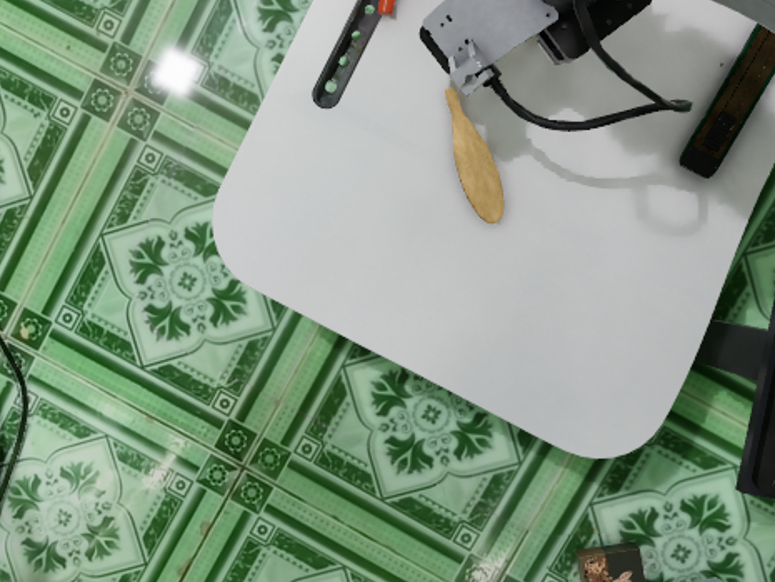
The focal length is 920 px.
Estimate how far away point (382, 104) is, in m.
0.72
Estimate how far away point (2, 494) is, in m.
1.03
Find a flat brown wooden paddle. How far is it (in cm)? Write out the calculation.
Pixel: (484, 190)
Edges: (446, 89), (496, 222)
Size in pixels = √((496 - 446)² + (222 - 89)²) = 142 px
Actual size ≈ 10.9 cm
Depth = focal length × actual size / size in pixels = 920 × 10.9 / 142 = 70.6 cm
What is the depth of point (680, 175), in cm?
70.0
